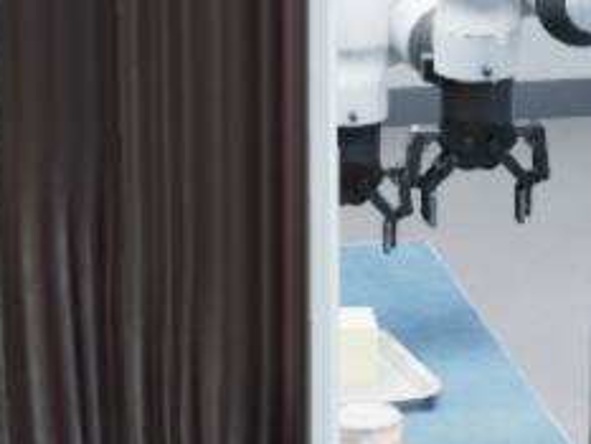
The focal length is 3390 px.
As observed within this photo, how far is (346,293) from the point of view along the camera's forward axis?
4.181 meters

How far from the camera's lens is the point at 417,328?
4056 mm

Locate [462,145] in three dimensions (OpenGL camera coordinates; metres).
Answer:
(0.169, 0.077, -3.431)

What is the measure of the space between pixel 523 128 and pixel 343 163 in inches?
15.36

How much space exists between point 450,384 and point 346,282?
37.9 cm

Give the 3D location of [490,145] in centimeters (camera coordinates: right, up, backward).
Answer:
(19.8, 7.7, -343.5)

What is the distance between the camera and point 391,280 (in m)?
4.228

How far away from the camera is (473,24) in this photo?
3.372m

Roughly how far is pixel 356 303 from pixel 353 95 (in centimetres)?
44.8

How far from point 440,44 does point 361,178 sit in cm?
44.7

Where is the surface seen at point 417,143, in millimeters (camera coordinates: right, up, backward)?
(123, 79, -3431)

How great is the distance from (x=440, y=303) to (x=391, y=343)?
21.1cm

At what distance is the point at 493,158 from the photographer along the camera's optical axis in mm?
3449

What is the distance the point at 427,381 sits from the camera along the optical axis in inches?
150.90

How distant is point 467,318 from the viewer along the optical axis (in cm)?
409.1

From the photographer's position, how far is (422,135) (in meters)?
3.430

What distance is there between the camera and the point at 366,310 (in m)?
3.897
